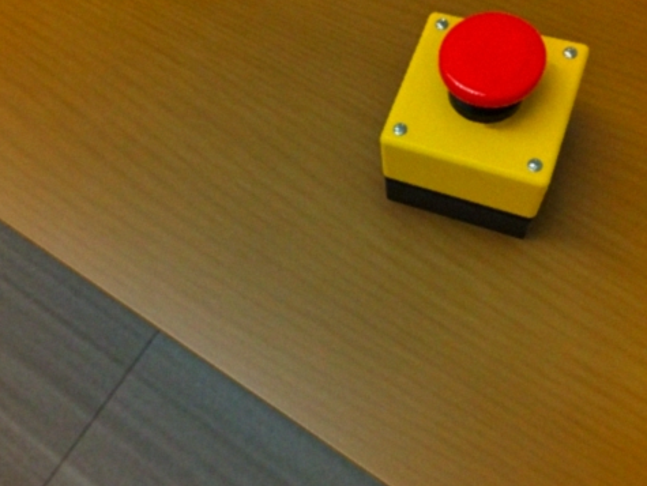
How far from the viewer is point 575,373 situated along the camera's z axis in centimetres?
27.6

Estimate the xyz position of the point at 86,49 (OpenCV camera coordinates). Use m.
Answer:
(-0.136, -0.111, 0.375)

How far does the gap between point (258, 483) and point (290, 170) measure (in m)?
0.772

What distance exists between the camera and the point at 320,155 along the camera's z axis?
33.0 centimetres

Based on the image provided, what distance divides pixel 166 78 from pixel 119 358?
818 mm

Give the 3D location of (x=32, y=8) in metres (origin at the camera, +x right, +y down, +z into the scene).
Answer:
(-0.175, -0.141, 0.393)

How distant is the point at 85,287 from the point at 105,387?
18.3 centimetres

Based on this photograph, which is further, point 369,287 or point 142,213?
point 142,213

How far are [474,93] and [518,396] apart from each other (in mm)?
128

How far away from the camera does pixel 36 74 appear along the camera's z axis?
374mm

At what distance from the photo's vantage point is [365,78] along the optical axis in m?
0.344

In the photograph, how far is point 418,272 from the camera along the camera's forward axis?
0.988 ft

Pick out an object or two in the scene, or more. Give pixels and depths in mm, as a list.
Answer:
- stop button [480, 115]: 254 mm

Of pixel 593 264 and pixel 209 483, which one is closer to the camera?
pixel 593 264

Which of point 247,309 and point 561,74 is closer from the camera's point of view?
point 561,74

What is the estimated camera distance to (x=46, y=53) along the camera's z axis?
0.378 metres

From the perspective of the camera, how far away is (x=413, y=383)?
0.283 metres

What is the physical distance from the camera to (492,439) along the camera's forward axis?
0.889 feet
